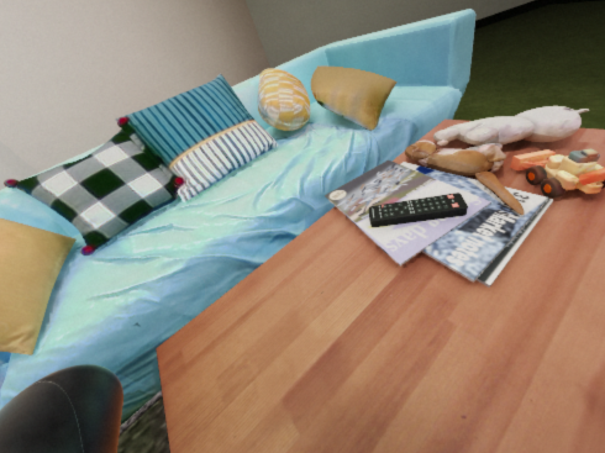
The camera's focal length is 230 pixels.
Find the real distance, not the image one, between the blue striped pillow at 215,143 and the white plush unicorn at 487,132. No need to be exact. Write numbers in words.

eighty-six centimetres

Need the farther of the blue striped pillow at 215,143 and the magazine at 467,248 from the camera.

the blue striped pillow

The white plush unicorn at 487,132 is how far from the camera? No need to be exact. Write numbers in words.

forty-three centimetres

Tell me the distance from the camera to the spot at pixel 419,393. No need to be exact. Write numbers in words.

twenty-five centimetres

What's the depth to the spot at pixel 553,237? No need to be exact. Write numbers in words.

thirty-one centimetres

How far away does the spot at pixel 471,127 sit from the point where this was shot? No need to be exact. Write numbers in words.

forty-eight centimetres

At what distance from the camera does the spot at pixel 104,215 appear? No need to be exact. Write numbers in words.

eighty-four centimetres

